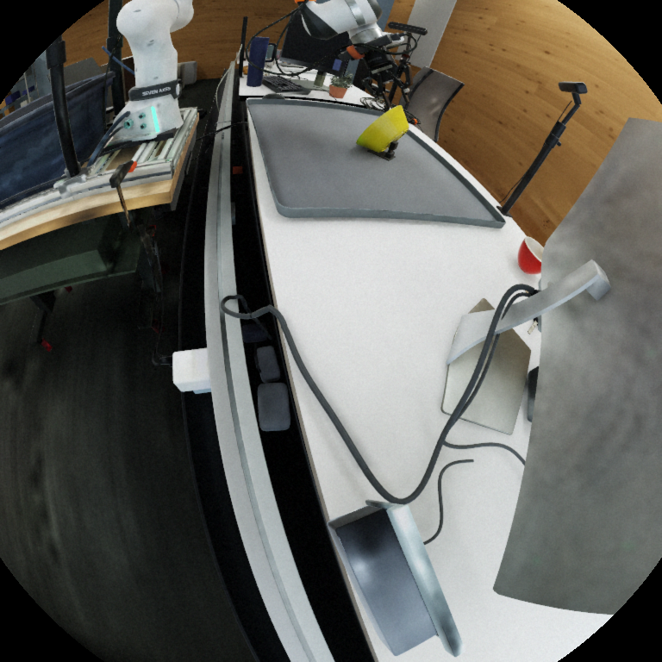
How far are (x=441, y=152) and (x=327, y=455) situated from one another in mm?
1114

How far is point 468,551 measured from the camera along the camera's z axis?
0.229 metres

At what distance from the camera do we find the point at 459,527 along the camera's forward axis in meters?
0.244

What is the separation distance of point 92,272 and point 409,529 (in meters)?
0.954

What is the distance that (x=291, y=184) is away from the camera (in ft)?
1.621

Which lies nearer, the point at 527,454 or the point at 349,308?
the point at 527,454

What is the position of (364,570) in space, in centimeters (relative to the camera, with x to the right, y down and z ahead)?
(2.7, 19.6, 16.6)

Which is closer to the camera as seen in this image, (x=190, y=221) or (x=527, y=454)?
(x=527, y=454)

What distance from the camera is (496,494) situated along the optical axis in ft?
0.892

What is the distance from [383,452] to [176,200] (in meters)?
0.676

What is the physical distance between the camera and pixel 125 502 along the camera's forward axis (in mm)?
669

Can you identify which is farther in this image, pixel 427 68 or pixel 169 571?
pixel 427 68

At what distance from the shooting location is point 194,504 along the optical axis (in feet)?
2.452

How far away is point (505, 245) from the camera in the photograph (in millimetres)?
584

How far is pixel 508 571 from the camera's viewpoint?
0.427 ft

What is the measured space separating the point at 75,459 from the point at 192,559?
60.2 cm

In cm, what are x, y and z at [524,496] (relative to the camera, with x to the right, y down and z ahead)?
(17.2, 14.7, 17.2)
